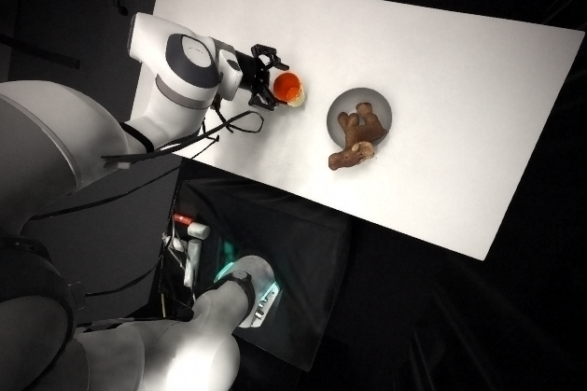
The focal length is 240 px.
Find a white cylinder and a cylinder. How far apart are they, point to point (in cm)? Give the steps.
White cylinder: pixel (195, 243), depth ~ 76.5 cm
Cylinder: pixel (200, 230), depth ~ 74.8 cm
Offset across the image ~ 4.7 cm
Depth offset = 76.5 - 74.8 = 1.7 cm
Straight-line distance = sqrt(offset across the image**2 + depth offset**2) = sqrt(4.7**2 + 1.7**2) = 5.0 cm
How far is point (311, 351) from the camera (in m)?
0.737
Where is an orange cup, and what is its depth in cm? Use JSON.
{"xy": [284, 82], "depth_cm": 68.7}
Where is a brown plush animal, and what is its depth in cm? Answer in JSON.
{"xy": [361, 135], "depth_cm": 61.9}
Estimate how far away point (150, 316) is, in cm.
128.2
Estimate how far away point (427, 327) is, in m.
1.302
